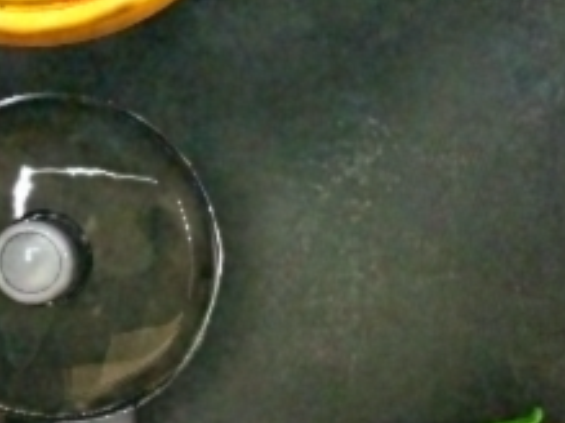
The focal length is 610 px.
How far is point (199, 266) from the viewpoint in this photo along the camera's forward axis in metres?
0.21

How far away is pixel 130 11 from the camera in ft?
0.44

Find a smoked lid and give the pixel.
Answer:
[60, 272]

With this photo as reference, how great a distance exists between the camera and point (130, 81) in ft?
0.84

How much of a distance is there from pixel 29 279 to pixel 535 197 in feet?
0.67

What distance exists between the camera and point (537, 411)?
0.24 metres

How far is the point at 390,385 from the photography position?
259 millimetres

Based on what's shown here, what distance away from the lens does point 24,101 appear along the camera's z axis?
0.21m

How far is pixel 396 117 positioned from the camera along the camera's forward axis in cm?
26.4

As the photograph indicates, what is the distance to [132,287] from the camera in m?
0.21

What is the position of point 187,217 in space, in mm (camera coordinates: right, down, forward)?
(-34, 3, 211)

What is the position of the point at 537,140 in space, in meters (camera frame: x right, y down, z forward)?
(0.106, -0.029, 0.268)
